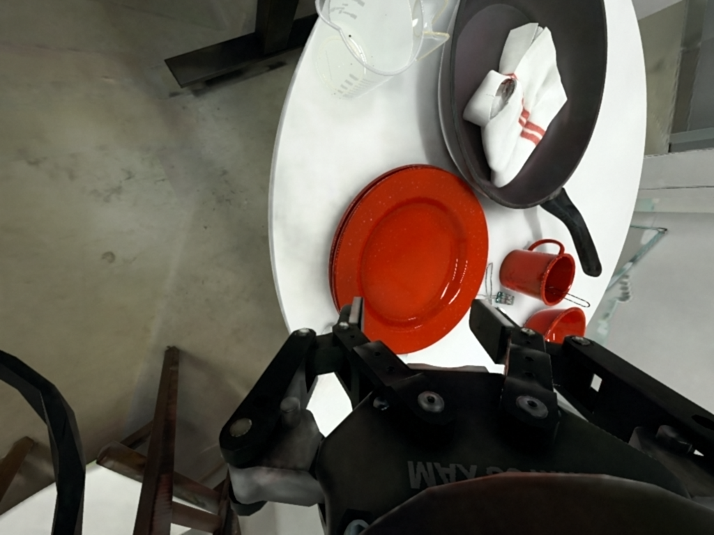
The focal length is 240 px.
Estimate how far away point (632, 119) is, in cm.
53.9
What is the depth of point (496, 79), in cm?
30.5
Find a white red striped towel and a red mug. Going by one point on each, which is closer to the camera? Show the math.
White red striped towel: at (516, 129), depth ≈ 35.4 cm
Red mug: at (542, 270), depth ≈ 39.3 cm
Depths: 35.4 < 39.3
Closer: white red striped towel
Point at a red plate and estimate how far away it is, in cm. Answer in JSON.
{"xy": [436, 252], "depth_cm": 36.3}
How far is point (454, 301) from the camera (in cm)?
38.7
